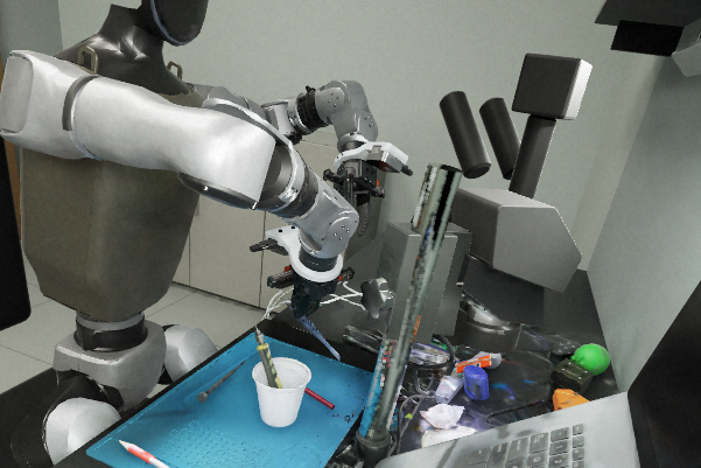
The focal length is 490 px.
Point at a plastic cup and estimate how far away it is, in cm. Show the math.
Pixel: (274, 414)
Edge pixels: (277, 357), (292, 423)
Size in the image = sqrt((292 - 277)**2 + (423 - 357)**2) = 68 px
Physical size ~ 8.3 cm
Depth = focal length * physical size / size in the image = 490 * 8.3 / 68 = 59.8 cm
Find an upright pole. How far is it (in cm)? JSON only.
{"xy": [439, 181], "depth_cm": 43.6}
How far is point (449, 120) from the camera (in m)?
0.549
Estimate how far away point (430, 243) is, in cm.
46.0
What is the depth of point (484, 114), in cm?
58.9
